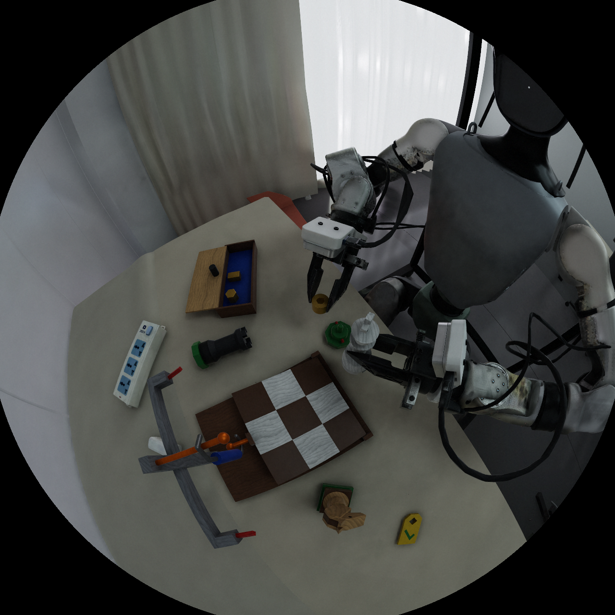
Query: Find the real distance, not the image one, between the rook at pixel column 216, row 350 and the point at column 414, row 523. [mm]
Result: ~433 mm
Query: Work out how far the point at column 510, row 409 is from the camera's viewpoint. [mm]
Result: ~153 mm
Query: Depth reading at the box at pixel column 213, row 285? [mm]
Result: ~411 mm
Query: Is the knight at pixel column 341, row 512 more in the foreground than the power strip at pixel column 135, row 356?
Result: yes
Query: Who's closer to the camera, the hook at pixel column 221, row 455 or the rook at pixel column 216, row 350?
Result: the hook
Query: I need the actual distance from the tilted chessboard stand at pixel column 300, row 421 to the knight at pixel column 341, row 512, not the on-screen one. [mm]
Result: ~140 mm
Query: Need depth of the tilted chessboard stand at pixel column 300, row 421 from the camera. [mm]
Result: ~278 mm
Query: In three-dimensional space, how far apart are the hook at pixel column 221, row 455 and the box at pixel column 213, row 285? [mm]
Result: ~324 mm
